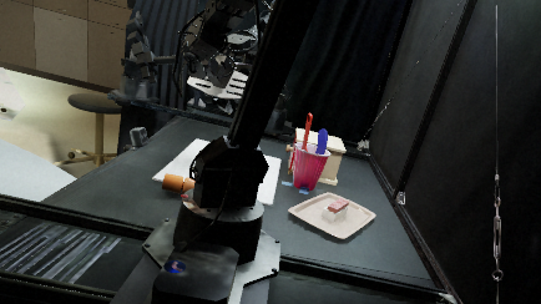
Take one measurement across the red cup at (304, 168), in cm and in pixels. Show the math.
Physical size ≈ 13.4 cm
Endpoints: (297, 188), (314, 145)
Size in the image = √((314 − 297)² + (188 − 145)²) = 46 px
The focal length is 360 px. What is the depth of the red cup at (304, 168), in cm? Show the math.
Distance from the camera = focal length × physical size ÷ size in the image = 360 × 13.4 ÷ 46 = 104.9 cm
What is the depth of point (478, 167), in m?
0.70
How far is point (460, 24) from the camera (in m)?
0.87
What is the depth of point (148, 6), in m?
1.30
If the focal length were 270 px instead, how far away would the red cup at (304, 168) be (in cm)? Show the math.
Distance from the camera = focal length × physical size ÷ size in the image = 270 × 13.4 ÷ 46 = 78.7 cm
